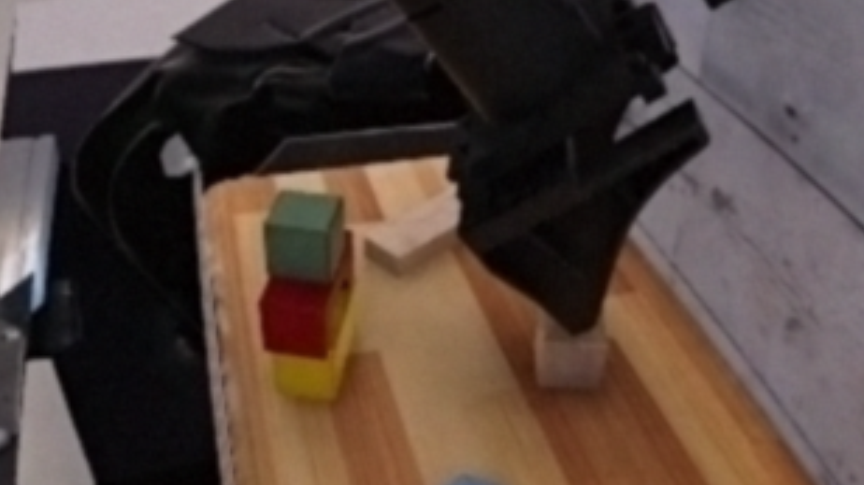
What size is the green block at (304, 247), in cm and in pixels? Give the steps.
Actual size ≈ 3.9 cm
Opposite edges: (304, 191), (304, 280)
Size in pixels = 280 − 191 = 89 px
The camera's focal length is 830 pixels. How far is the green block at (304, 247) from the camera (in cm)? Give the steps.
Depth = focal length × actual size / size in pixels = 830 × 3.9 / 89 = 36.4 cm
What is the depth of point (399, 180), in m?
0.543
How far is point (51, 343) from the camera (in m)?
0.423
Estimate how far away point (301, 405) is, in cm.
37.1
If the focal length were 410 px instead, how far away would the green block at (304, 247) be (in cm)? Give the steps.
Depth = focal length × actual size / size in pixels = 410 × 3.9 / 89 = 18.0 cm
